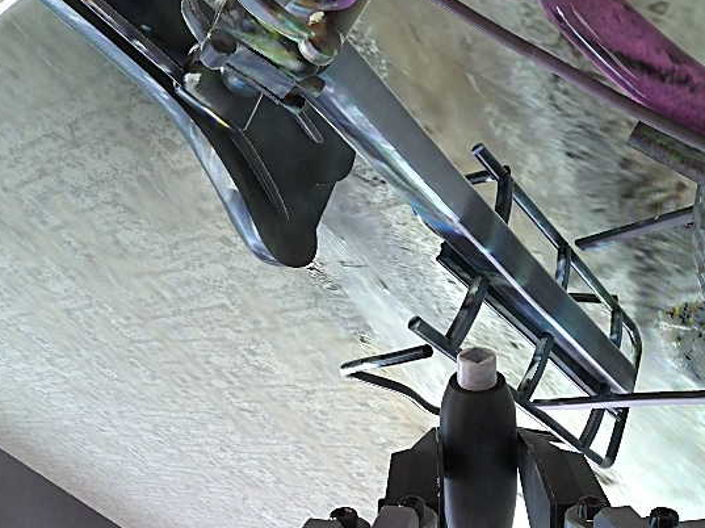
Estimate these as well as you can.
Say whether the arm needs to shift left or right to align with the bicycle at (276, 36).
left
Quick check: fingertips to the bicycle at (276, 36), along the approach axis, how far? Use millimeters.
120 mm
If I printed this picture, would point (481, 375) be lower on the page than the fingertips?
no
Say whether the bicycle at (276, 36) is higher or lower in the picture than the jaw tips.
higher
